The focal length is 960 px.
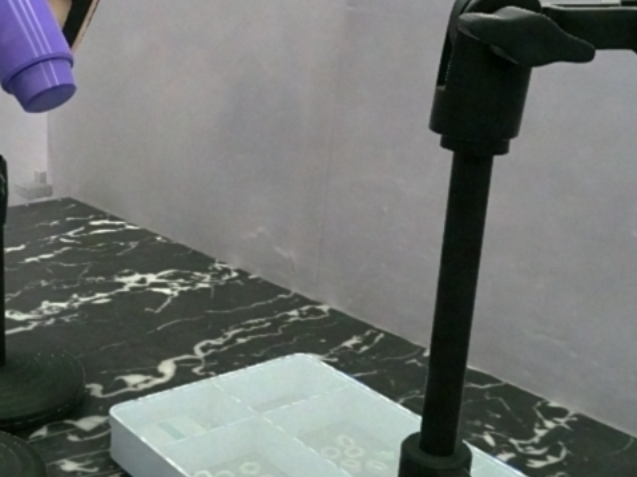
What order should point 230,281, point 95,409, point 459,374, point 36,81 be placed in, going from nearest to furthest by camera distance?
point 459,374 → point 36,81 → point 95,409 → point 230,281

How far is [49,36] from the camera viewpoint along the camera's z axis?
0.360m

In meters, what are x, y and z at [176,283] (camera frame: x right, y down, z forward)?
(-0.118, 0.038, 0.798)

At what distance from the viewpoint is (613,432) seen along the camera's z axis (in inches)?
24.07

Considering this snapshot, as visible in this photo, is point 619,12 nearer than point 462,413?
Yes

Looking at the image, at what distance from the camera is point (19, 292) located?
2.464ft

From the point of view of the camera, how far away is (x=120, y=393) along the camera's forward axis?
1.985 feet

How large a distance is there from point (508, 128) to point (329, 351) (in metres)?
0.483

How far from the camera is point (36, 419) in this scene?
0.552m

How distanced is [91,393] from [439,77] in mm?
433

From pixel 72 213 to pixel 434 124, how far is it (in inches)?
31.00

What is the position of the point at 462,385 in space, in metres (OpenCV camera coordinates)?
(0.037, 0.038, 0.249)

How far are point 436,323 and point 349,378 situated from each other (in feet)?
1.149

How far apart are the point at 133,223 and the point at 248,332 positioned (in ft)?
0.921

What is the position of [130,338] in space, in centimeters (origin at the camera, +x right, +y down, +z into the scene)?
(-13.4, 7.1, 68.7)

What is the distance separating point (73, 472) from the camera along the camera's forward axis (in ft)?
1.692

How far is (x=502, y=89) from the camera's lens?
0.219m

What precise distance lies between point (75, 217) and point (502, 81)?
78.7 cm

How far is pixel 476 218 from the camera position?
0.766 feet

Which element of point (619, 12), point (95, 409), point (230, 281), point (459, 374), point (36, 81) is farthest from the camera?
point (230, 281)

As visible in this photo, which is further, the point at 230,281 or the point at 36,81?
the point at 230,281

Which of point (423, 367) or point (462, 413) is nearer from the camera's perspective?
point (462, 413)

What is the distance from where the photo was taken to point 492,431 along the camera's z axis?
0.600 metres
